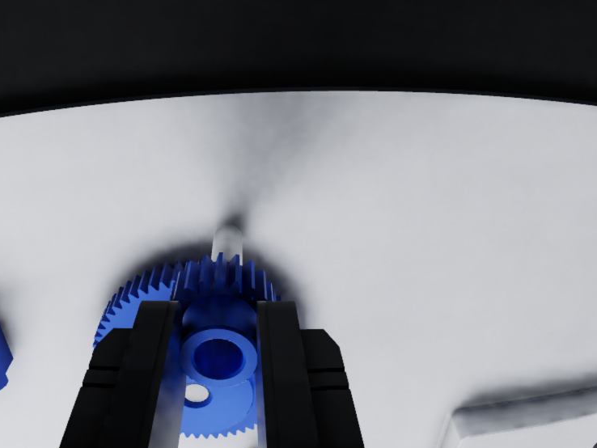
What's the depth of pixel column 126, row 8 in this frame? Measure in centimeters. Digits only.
10.9
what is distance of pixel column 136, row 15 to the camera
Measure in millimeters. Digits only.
110
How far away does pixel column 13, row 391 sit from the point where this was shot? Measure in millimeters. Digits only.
149
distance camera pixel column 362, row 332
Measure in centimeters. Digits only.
15.0
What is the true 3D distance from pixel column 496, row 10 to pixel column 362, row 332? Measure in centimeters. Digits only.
10.0
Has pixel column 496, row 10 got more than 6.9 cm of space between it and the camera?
Yep
